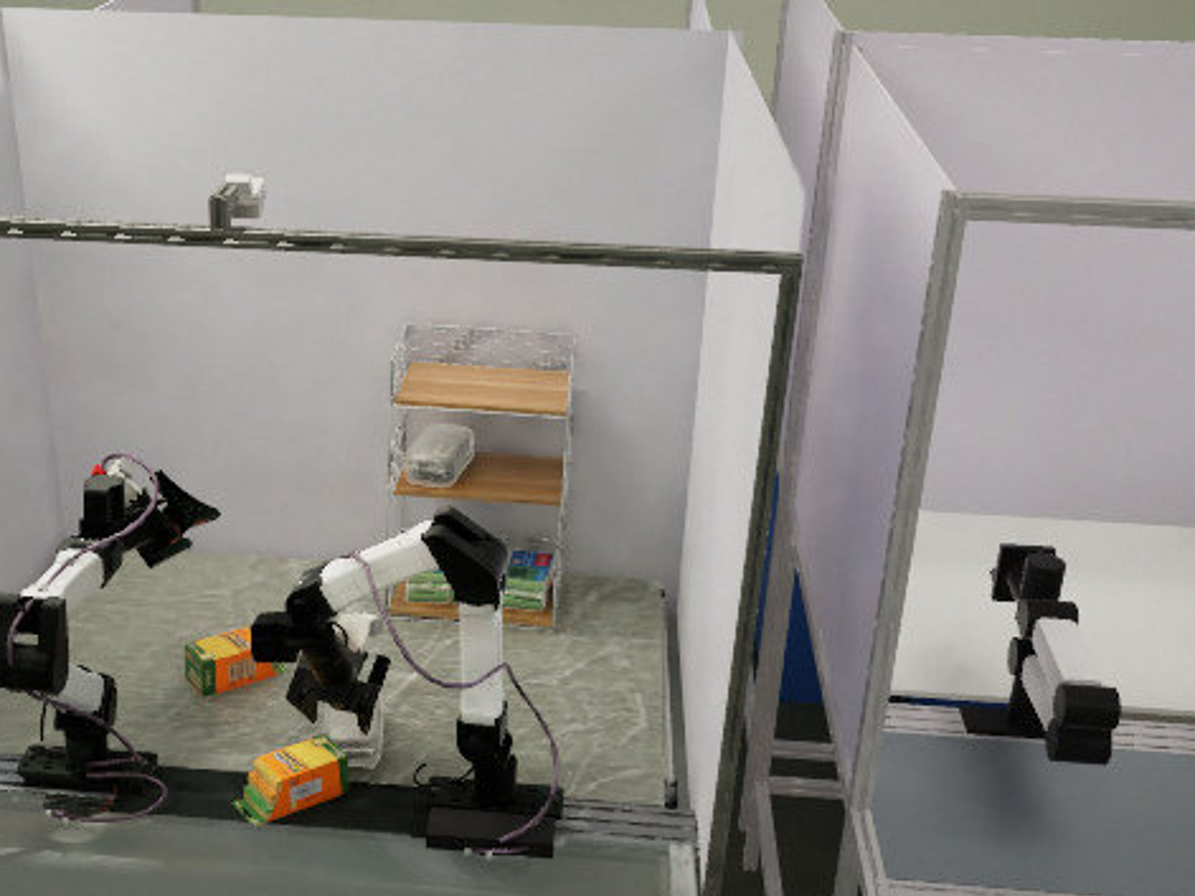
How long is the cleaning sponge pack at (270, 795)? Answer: close to 0.16m
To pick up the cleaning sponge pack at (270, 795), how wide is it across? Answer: That'd be about 0.09m.
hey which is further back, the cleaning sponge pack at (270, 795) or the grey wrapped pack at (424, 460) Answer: The grey wrapped pack is the more distant one.
